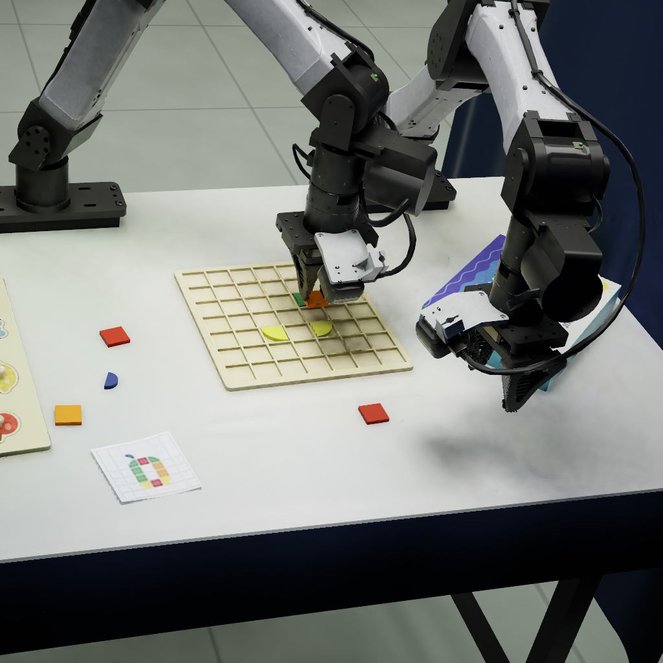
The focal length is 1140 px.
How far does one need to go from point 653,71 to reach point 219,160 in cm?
186.3

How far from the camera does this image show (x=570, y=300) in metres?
1.004

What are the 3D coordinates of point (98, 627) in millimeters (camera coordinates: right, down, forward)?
(-221, 280, 1074)

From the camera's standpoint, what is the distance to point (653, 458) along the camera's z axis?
1.224 m

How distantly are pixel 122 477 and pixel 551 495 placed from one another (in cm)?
43.1

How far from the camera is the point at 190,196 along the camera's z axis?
151.2 centimetres

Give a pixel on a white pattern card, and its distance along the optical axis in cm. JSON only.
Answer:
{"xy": [140, 465], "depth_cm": 109.9}

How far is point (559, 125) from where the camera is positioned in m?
1.040

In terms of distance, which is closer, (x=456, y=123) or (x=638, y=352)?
(x=638, y=352)

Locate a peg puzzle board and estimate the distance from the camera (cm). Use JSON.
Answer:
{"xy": [33, 425], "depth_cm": 111.4}

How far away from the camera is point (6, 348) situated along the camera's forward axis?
3.938 feet

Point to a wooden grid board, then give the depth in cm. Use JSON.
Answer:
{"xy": [226, 332], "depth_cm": 128.1}

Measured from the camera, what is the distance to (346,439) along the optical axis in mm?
1175

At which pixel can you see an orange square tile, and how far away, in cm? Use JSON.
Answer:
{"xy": [66, 414], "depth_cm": 113.4}

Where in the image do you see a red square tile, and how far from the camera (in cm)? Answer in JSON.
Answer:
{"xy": [369, 417], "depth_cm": 120.0}

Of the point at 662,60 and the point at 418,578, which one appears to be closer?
the point at 418,578

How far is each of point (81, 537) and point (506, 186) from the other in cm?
50.1

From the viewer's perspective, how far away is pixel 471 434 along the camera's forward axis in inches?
47.65

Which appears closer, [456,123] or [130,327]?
[130,327]

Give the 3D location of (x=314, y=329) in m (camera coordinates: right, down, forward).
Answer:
(-0.020, -0.002, 1.305)

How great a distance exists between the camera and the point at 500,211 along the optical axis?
1607 millimetres

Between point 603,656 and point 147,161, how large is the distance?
5.850 feet
